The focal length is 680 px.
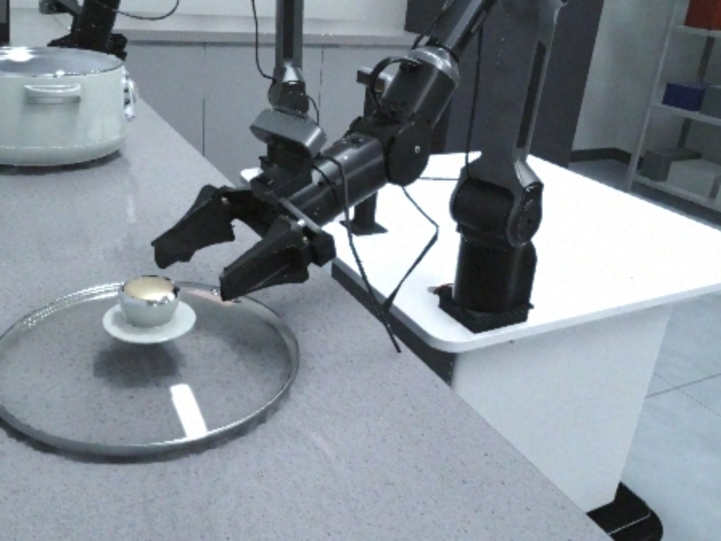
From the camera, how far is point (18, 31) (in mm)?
2071

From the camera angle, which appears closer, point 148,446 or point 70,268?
point 148,446

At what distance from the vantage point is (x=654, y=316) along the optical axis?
1253 millimetres

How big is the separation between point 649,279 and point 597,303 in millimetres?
143

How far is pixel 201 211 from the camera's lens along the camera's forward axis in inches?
22.36

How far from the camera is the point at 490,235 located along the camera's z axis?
0.800 meters

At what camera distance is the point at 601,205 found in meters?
1.329

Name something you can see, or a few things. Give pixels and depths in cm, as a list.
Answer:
- pale pot [24, 103]: 85.3 cm
- clear glass pot lid [237, 359]: 50.6 cm

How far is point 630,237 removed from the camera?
1182 millimetres

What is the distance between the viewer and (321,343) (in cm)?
58.6

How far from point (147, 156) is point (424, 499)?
2.469ft

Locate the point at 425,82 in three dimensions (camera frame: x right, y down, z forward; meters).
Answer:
(0.060, -0.172, 0.621)

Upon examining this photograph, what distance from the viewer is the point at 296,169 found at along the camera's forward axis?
556 mm

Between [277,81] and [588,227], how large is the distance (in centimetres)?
61.2

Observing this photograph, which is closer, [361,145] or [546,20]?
[361,145]

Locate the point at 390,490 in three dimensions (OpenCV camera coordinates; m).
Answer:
(0.018, 0.137, 0.438)

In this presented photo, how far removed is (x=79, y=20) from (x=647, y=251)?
1016 mm

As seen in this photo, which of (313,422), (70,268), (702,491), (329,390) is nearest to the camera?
(313,422)
